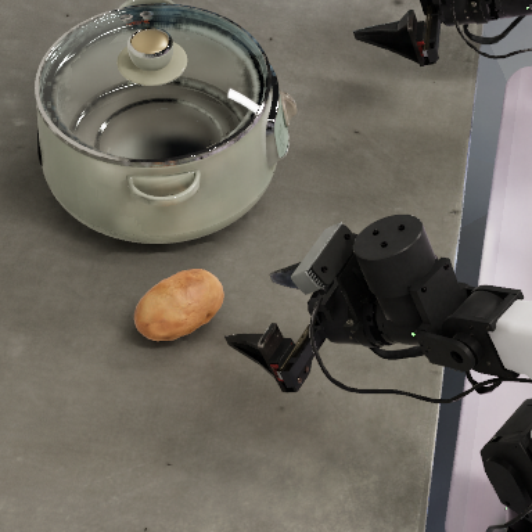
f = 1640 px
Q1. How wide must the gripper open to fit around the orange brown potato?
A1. Approx. 0.06 meters

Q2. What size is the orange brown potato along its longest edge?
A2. Approx. 0.09 meters

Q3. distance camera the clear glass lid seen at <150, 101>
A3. Approx. 1.62 meters

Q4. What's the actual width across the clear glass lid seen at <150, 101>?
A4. Approx. 0.24 meters

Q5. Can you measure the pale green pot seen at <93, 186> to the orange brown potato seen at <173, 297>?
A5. Approx. 0.15 meters

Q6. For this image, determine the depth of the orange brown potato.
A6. Approx. 1.59 meters

